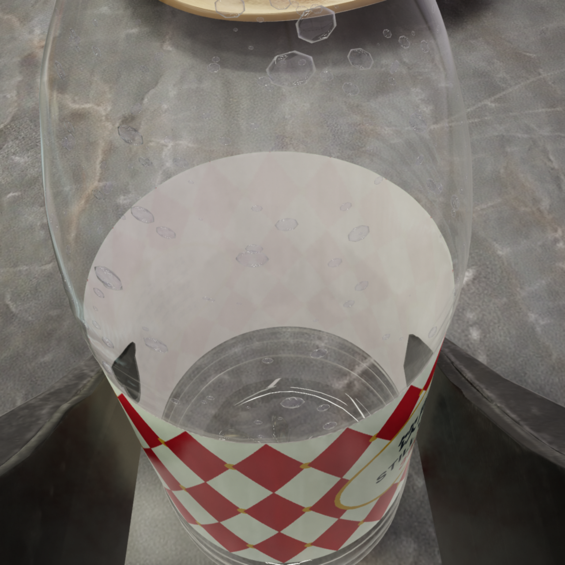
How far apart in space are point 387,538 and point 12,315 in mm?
148

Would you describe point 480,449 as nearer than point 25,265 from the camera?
Yes

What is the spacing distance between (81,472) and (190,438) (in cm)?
2.0

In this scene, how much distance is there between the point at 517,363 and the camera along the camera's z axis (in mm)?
217

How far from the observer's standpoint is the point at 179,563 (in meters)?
0.187

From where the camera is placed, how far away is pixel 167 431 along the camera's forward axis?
0.097 m

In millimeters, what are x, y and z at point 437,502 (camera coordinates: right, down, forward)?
(29, 41, 127)

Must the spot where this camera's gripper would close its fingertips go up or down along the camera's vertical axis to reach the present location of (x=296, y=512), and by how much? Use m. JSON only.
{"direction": "down", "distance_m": 0.031}

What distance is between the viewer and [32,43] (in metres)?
0.338

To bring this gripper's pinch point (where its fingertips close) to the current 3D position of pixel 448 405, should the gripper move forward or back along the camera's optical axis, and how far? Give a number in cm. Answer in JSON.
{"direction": "back", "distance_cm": 3.0}

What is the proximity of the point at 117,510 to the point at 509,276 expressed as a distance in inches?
6.50

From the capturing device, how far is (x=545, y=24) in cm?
32.4

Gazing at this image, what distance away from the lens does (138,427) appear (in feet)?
0.356

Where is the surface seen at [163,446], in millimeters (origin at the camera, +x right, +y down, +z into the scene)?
(-19, 26, 105)

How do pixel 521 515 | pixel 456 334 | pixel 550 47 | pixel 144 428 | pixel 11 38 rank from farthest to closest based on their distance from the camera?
pixel 11 38
pixel 550 47
pixel 456 334
pixel 144 428
pixel 521 515

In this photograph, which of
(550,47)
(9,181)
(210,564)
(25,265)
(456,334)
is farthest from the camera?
(550,47)

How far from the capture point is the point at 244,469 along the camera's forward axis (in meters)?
0.101

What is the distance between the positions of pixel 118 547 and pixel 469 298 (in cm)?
15.2

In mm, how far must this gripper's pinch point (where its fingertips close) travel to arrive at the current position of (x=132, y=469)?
42

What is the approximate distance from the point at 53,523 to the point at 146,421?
0.061 feet

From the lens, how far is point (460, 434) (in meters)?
0.107

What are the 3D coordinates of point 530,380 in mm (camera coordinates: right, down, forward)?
(78, 31, 213)

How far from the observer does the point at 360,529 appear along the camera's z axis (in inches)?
5.42

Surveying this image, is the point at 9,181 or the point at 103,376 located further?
the point at 9,181

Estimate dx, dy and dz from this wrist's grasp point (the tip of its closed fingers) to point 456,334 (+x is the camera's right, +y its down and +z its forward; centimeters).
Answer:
(5.9, 0.9, 8.2)

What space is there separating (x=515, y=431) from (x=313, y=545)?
2.46 inches

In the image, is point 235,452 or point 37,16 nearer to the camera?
point 235,452
